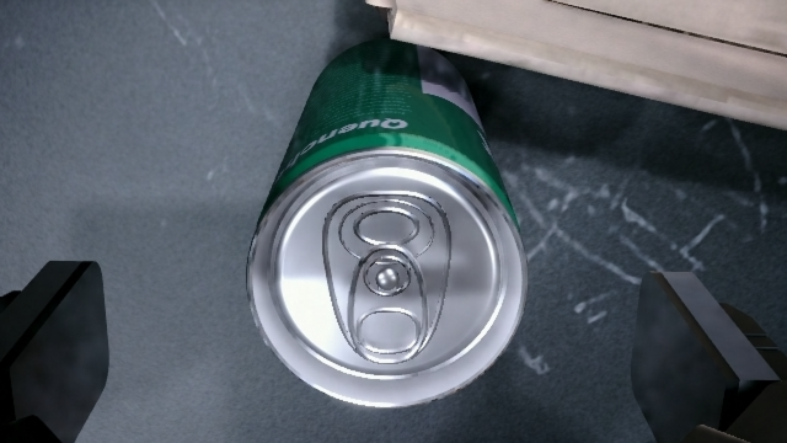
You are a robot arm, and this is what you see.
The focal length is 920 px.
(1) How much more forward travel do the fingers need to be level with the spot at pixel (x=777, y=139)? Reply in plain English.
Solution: Around 145 mm forward.
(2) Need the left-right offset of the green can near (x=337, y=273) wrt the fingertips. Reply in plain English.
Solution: My estimate is 7 mm to the left.
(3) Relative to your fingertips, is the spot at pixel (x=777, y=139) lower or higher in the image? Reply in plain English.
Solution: In the image, the spot at pixel (x=777, y=139) appears higher than the fingertips.
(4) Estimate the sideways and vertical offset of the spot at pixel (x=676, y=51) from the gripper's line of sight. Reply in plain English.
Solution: Approximately 76 mm to the right and 27 mm up.
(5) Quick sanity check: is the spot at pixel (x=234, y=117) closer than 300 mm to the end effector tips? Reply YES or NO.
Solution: YES
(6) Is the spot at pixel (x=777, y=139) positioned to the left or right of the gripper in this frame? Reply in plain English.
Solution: Right, no doubt.
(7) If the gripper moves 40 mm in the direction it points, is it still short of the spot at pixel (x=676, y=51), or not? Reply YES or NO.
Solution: YES
